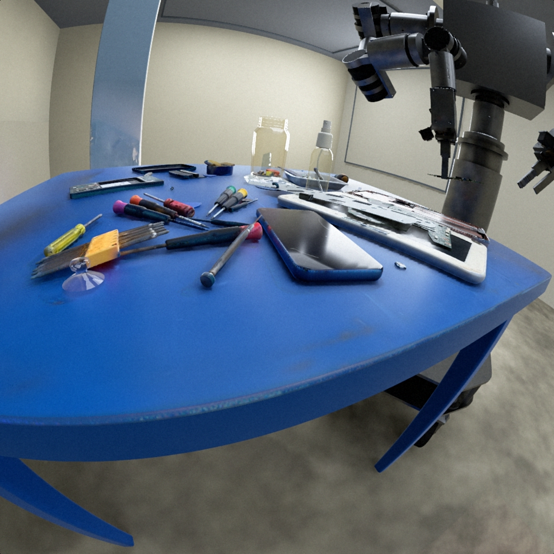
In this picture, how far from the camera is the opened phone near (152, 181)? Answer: Close to 15.5 in.
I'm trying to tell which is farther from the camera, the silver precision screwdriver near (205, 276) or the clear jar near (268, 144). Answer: The clear jar.
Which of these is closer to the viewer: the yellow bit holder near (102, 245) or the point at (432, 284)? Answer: I'd say the yellow bit holder near (102, 245).
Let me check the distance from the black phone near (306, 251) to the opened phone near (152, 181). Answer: It's about 13.2 in.
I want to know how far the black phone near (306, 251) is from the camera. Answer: Roughly 7.5 in.
